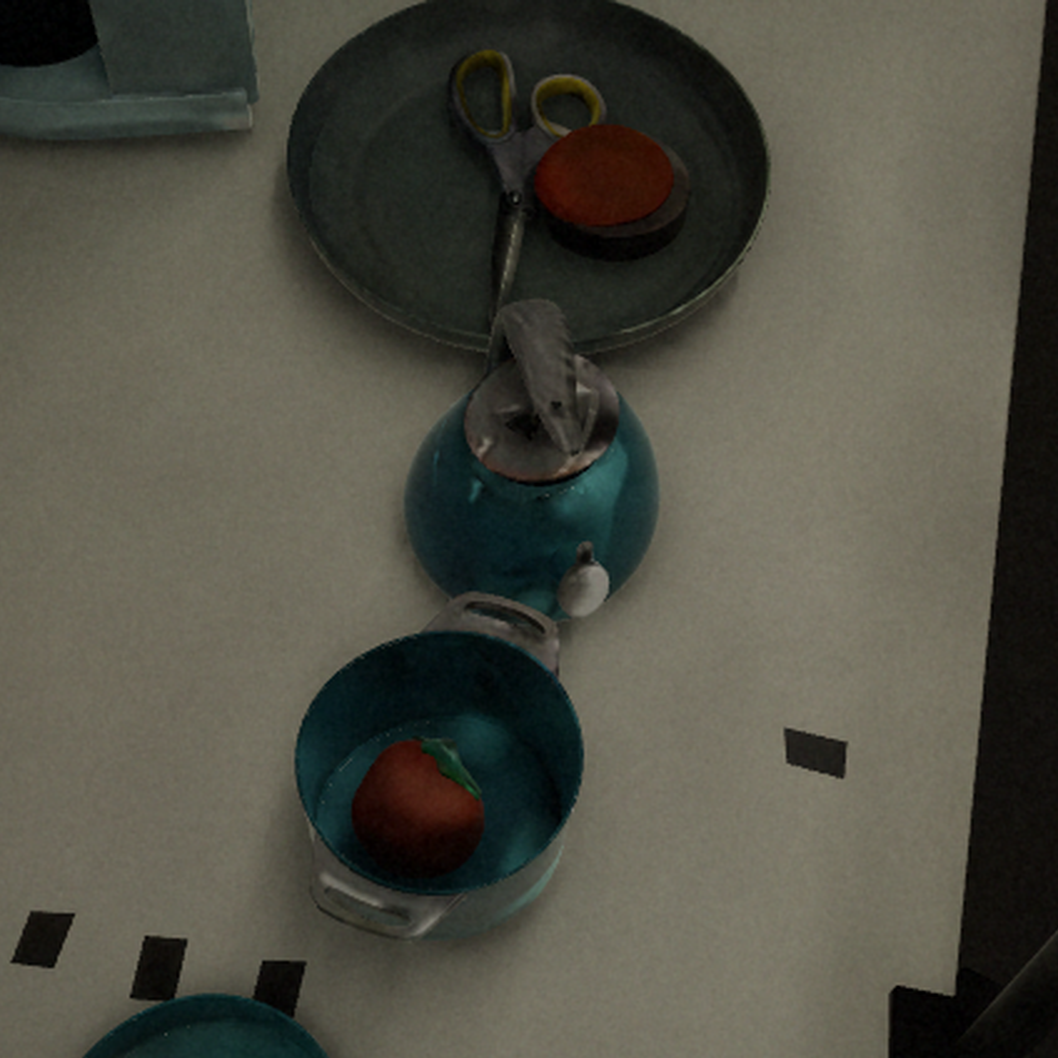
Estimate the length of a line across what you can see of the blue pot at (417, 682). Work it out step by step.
Actual size ~ 12.8 cm
Edges: (423, 629), (461, 937)
Size in pixels = sqrt((461 - 423)**2 + (937 - 629)**2) = 310 px
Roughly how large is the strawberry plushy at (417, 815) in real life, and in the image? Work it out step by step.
Actual size ~ 6.1 cm
Edges: (417, 736), (417, 877)
Size in pixels = 877 - 736 = 141 px
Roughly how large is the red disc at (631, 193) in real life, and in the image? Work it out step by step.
Actual size ~ 8.2 cm
Edges: (537, 193), (691, 193)
Size in pixels = 691 - 537 = 154 px
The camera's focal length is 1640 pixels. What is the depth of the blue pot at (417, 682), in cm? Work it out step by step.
Distance = focal length * actual size / size in pixels = 1640 * 12.8 / 310 = 67.7 cm
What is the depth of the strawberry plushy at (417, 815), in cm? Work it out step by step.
Distance = focal length * actual size / size in pixels = 1640 * 6.1 / 141 = 71.0 cm
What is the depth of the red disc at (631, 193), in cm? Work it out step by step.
Distance = focal length * actual size / size in pixels = 1640 * 8.2 / 154 = 87.3 cm
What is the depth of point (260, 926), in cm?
68.8
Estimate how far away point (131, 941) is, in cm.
68.1
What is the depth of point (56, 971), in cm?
67.2
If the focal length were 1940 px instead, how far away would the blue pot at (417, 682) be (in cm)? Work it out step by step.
Distance = focal length * actual size / size in pixels = 1940 * 12.8 / 310 = 80.1 cm
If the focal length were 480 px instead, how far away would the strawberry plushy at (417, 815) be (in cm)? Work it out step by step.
Distance = focal length * actual size / size in pixels = 480 * 6.1 / 141 = 20.8 cm
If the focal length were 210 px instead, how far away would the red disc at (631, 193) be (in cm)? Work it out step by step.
Distance = focal length * actual size / size in pixels = 210 * 8.2 / 154 = 11.2 cm
